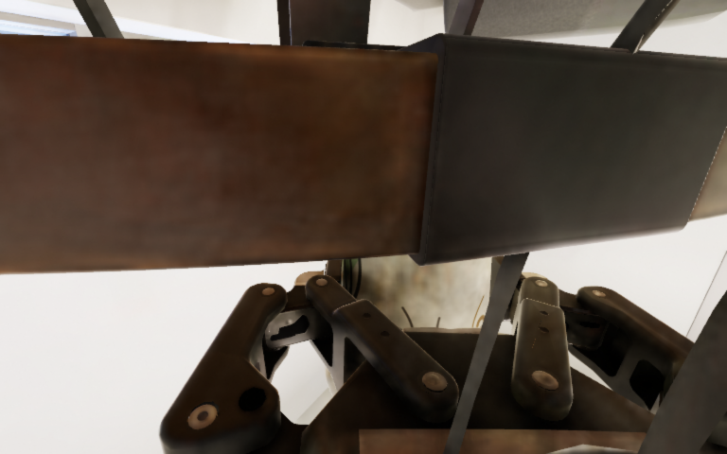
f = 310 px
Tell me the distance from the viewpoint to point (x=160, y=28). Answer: Approximately 797 mm
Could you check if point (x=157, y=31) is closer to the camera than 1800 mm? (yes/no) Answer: Yes
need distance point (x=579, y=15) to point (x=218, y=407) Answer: Approximately 1584 mm
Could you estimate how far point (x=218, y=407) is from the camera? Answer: Approximately 68 mm
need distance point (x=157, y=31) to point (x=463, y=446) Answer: Approximately 1104 mm
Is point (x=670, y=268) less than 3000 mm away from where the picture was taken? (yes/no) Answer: Yes
